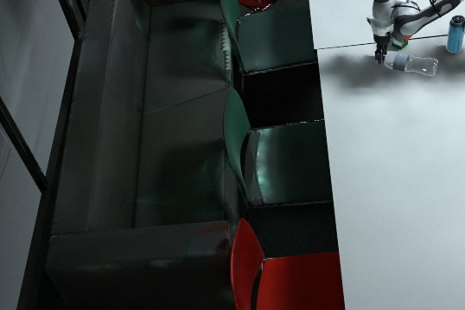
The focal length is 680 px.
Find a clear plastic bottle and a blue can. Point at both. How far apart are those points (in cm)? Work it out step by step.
Clear plastic bottle: at (417, 64), depth ≈ 290.6 cm
Blue can: at (456, 35), depth ≈ 290.2 cm
Gap in the image plane ≈ 20.7 cm
Depth gap = 290.6 − 290.2 = 0.4 cm
Distance = √(gap in the image plane² + depth gap²) = √(20.7² + 0.4²) = 20.7 cm
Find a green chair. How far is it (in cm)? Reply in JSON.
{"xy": [268, 178], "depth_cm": 313.9}
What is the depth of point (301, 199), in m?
2.987
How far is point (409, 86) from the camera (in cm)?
291.5
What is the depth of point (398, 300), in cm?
232.1
